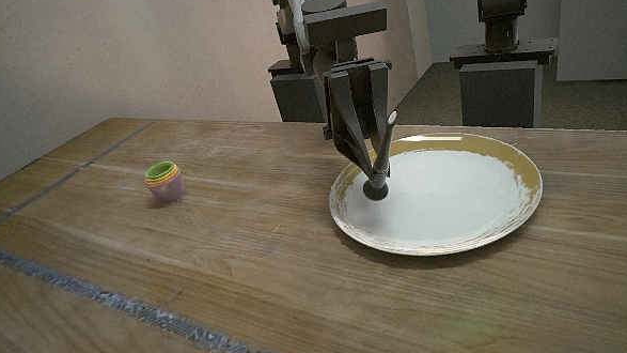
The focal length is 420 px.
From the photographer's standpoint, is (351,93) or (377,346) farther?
(351,93)

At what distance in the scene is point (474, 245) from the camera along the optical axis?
0.436 metres

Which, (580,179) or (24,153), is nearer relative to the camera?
(580,179)

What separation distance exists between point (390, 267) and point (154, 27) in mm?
1176

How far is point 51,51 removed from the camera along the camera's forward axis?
1.079m

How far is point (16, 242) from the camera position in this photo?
0.726 metres

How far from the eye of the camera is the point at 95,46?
116.8cm

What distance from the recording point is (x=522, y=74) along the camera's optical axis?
0.810 m

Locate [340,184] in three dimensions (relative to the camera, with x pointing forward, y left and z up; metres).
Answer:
(0.597, -0.038, -0.012)

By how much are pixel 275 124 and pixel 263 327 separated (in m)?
0.511

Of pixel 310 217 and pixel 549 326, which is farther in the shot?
pixel 310 217

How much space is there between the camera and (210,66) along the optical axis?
1.507 m

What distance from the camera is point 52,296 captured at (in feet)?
1.870

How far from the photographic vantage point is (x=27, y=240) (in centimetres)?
72.2

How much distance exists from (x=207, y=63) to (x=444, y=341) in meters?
1.343

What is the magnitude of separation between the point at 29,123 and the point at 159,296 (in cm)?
79.7

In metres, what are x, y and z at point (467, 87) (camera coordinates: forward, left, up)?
(0.878, -0.322, 0.187)
